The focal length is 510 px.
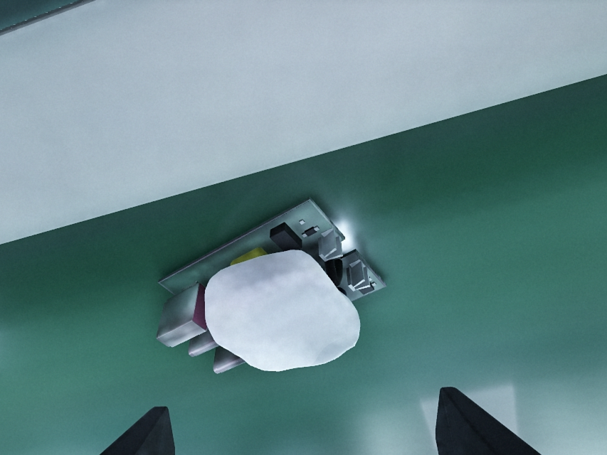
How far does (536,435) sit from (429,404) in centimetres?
5.3

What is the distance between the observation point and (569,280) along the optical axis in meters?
0.14

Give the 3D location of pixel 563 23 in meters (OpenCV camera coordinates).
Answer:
(0.045, -0.036, 0.089)

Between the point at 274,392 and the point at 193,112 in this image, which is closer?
the point at 193,112

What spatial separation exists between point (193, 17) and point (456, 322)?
113 millimetres

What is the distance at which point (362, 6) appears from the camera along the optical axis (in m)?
0.09

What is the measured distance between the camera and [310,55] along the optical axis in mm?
92

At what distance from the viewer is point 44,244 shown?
131 mm

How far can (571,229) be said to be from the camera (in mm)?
129

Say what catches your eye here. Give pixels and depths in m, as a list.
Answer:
- circuit board (284, 261): 0.116 m

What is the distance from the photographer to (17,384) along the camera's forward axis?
0.567 feet

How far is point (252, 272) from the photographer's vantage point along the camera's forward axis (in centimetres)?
11.8

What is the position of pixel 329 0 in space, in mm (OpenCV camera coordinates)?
(4, -38, 86)

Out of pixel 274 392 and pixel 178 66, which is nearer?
pixel 178 66

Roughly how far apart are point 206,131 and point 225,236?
0.03 meters

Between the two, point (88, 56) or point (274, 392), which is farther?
point (274, 392)

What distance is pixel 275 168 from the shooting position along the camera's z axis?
0.380ft

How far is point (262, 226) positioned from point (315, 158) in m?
0.02
